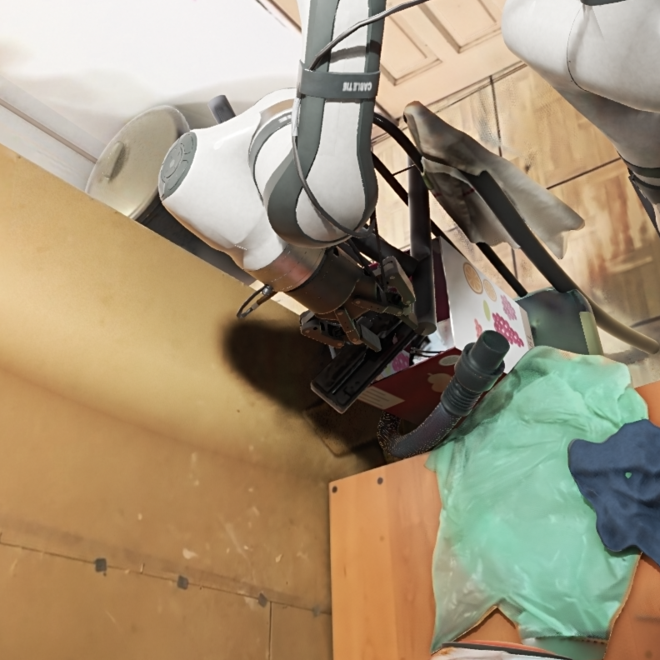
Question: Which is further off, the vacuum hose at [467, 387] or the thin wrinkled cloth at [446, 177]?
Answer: thin wrinkled cloth

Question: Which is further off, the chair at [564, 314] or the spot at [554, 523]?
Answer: chair at [564, 314]

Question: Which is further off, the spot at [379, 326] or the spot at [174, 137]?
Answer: spot at [174, 137]

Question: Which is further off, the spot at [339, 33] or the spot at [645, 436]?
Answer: spot at [645, 436]

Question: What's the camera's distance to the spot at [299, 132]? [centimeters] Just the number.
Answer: 63.7

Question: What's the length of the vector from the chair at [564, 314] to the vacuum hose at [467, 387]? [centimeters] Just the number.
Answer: 39.8

